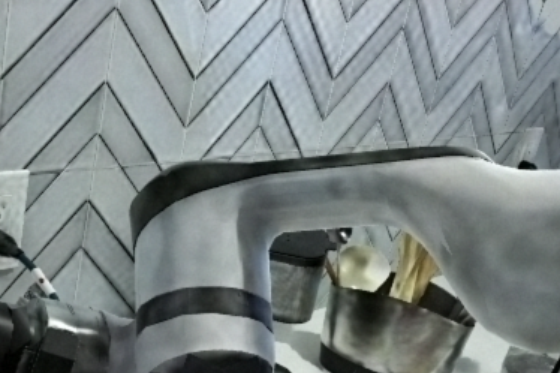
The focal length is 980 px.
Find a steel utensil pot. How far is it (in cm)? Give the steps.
Pixel: (373, 360)
Edge pixels: (325, 317), (460, 354)
Apparent size = sqrt((460 - 325)**2 + (354 - 317)**2) = 140 px
Actual size ~ 20.5 cm
Depth = focal length * actual size / apparent size = 980 * 20.5 / 140 = 143.5 cm
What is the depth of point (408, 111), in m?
1.66
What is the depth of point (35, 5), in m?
1.05
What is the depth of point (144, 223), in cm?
68.4
